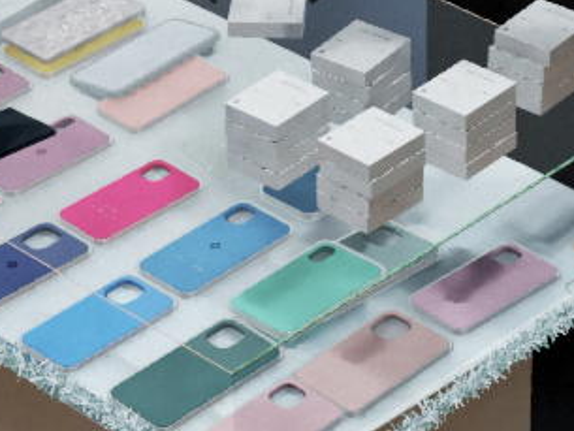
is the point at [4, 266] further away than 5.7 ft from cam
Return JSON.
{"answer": true}
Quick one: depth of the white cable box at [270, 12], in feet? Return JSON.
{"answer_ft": 10.5}
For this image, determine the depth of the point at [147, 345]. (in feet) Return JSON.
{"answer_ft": 10.0}
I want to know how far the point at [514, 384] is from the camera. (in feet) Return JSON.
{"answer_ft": 10.5}
